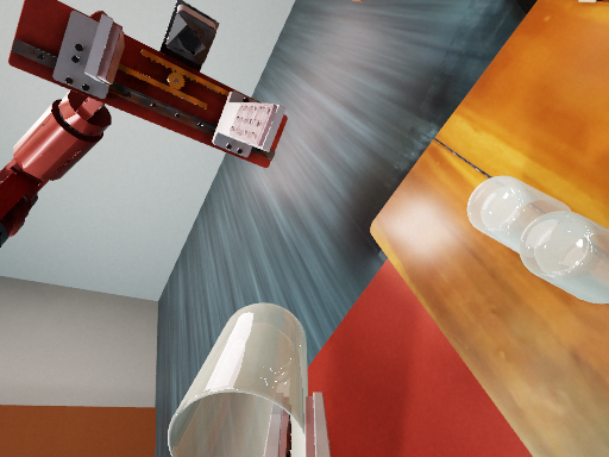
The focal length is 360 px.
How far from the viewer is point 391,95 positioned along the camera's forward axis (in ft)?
3.975

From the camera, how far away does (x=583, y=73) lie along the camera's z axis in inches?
11.27

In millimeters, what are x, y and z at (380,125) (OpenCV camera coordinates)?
(259, -353, 1222)

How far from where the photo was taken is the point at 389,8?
54.09 inches

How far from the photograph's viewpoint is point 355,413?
61.0 cm

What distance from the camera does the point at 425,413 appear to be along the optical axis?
502 mm

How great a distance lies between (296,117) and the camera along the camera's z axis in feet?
6.018

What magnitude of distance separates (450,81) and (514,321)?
908mm

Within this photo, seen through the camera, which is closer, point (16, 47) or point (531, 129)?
point (16, 47)

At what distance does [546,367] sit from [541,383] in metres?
0.012

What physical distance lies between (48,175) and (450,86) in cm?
97.4

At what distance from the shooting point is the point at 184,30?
211mm

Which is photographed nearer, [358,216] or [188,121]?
[188,121]

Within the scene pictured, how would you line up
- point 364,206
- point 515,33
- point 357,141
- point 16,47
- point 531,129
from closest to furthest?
point 16,47, point 531,129, point 515,33, point 364,206, point 357,141

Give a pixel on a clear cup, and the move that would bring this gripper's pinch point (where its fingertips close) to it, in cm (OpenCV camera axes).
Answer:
(582, 255), offset (15.5, -5.6, 6.1)

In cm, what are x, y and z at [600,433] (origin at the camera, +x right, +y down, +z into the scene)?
(18.2, 12.7, 22.0)

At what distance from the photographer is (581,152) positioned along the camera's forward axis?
10.70 inches

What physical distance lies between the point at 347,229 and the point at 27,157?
3.044 feet
